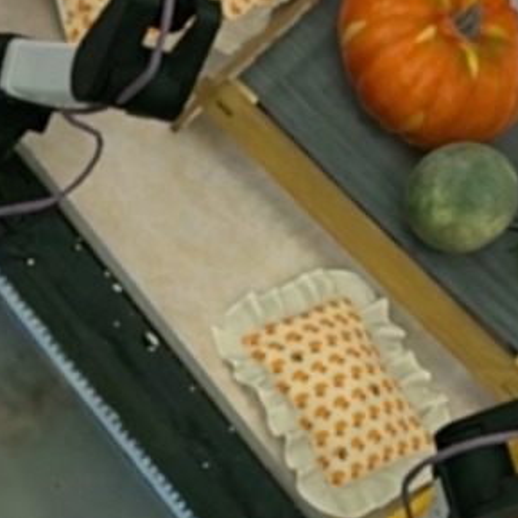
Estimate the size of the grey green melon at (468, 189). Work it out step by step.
Actual size ≈ 12.4 cm
Edges: (421, 237), (502, 156)
Apparent size = √((502 − 421)² + (237 − 156)²) = 115 px
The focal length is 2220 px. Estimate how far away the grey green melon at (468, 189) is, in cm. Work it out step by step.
Depth = focal length × actual size / apparent size = 2220 × 12.4 / 115 = 239.4 cm
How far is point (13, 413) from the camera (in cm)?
212.9
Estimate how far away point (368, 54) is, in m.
2.411
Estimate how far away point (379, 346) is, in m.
2.403
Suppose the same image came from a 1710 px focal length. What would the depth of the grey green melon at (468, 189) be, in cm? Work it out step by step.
Depth = focal length × actual size / apparent size = 1710 × 12.4 / 115 = 184.4 cm
